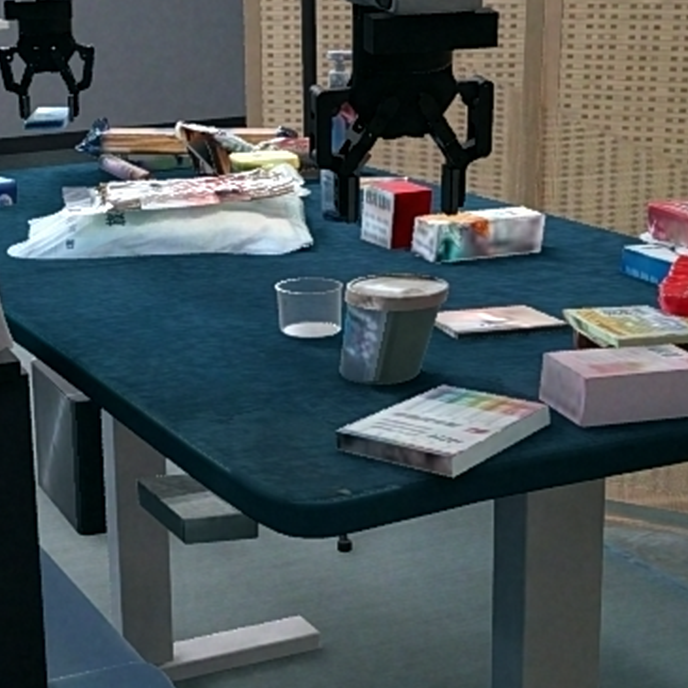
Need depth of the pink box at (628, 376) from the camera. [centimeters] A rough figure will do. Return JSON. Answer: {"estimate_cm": 115}
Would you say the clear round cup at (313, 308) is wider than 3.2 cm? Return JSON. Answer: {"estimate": true}
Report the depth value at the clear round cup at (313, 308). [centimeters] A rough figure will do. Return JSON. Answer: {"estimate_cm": 140}
